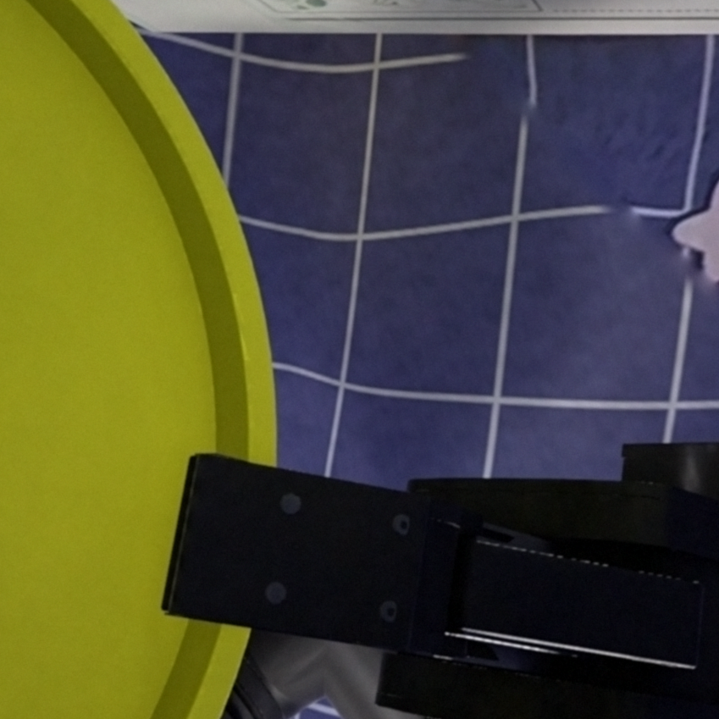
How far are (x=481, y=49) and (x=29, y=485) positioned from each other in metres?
0.612

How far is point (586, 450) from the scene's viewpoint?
741mm

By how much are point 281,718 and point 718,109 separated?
0.412 m

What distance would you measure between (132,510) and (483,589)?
0.211 feet

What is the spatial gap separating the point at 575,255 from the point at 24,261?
22.20 inches

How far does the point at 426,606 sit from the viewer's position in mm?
221

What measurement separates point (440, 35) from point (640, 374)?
241 millimetres

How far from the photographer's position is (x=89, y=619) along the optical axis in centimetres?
21.6

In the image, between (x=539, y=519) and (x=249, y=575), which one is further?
(x=539, y=519)

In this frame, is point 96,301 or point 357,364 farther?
point 357,364

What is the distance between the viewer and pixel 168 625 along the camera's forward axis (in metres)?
0.226

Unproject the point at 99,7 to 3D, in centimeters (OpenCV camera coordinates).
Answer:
(-4.3, -5.9, 21.2)

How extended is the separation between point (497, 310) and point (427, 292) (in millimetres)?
46

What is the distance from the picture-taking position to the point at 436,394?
2.558 ft

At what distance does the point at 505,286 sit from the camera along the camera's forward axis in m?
0.764

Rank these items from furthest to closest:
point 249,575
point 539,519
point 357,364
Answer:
point 357,364, point 539,519, point 249,575

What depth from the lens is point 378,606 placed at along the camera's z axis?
0.708 ft

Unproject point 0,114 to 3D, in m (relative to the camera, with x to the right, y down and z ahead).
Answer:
(-0.059, -0.040, 0.211)

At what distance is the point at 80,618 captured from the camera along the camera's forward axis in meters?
0.215

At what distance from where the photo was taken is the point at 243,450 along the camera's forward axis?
228 mm

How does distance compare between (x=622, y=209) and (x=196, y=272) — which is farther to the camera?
(x=622, y=209)

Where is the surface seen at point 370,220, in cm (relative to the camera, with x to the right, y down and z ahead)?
(0.7, -8.7, 80.4)

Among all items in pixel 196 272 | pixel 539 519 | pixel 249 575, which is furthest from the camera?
pixel 539 519
